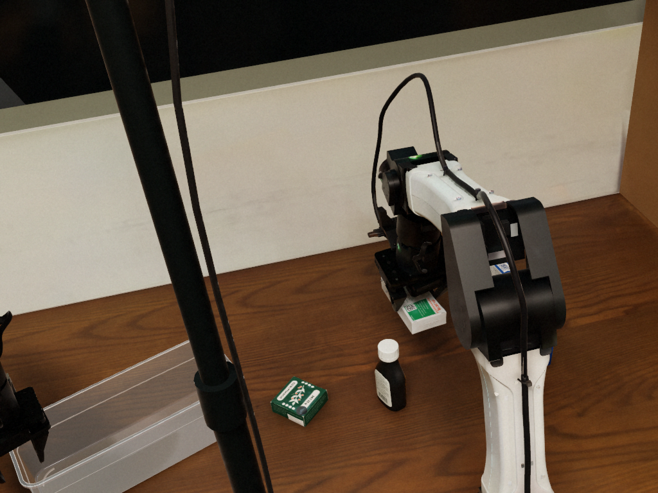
Prompt: What depth would a depth sensor at the camera report for pixel [390, 6]?
(a) 127.6 cm (b) 60.9 cm (c) 267.1 cm (d) 29.1 cm
Response: a

Prompt: Do you think pixel [547, 287] or the black bottle seen at [392, 383] is closer to the camera?
(a) pixel [547, 287] (b) the black bottle seen at [392, 383]
Response: a

Prompt: ok so pixel [182, 131] and the dark green small box seen at [307, 397], which one is further away from the camera in this shot
(a) the dark green small box seen at [307, 397] (b) pixel [182, 131]
Response: a

Prompt: Please report the distance between the lens and pixel [266, 196].
(a) 137.2 cm (b) 258.7 cm
Response: a

Prompt: How far is pixel [366, 320] from where the picture was taken?
(a) 84.4 cm (b) 128.3 cm
Response: b

